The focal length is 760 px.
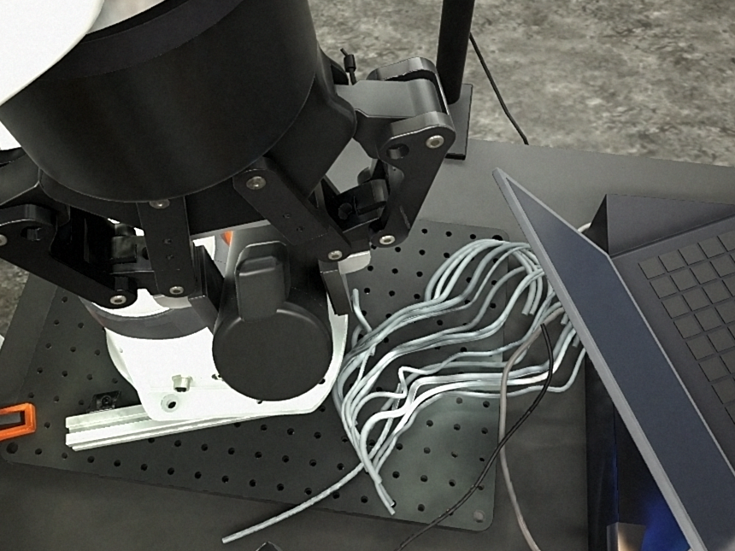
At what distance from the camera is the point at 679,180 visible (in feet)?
2.761

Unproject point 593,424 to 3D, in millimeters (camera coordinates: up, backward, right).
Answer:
(-135, -689, 204)

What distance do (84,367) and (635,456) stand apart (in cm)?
50.6

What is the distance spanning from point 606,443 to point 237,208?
1.690ft

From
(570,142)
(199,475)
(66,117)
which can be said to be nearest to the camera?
(66,117)

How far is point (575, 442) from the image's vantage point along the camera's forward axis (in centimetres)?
71.1

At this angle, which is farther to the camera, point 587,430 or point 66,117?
point 587,430

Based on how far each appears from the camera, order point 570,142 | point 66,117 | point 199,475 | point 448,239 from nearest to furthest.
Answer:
point 66,117 → point 199,475 → point 448,239 → point 570,142

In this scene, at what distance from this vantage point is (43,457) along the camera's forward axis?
0.690 metres

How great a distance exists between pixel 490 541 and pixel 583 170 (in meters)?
0.415

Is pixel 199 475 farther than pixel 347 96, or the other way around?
pixel 199 475

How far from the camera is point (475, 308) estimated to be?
0.756m

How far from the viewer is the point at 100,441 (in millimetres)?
679

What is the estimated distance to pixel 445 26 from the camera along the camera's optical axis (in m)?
0.775

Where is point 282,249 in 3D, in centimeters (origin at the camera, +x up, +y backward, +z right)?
(0.8, -24.3, -2.7)

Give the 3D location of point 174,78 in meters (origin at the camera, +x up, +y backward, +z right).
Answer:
(0.036, -0.135, -0.035)

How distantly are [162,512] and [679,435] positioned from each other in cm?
45.1

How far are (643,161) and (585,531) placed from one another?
0.413 meters

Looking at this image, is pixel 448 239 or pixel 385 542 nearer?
pixel 385 542

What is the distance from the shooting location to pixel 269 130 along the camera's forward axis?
0.162 meters

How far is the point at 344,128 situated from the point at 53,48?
9.4 cm

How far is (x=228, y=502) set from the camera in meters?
0.688

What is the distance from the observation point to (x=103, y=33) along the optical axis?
12.2cm
